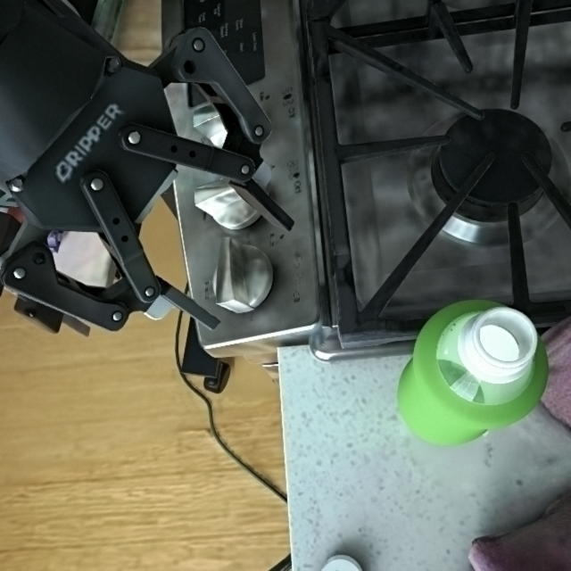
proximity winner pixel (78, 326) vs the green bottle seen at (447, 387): the green bottle seen at (447, 387)
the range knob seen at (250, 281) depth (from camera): 44.7 cm
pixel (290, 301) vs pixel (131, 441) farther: pixel (131, 441)
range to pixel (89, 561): 128.7 cm
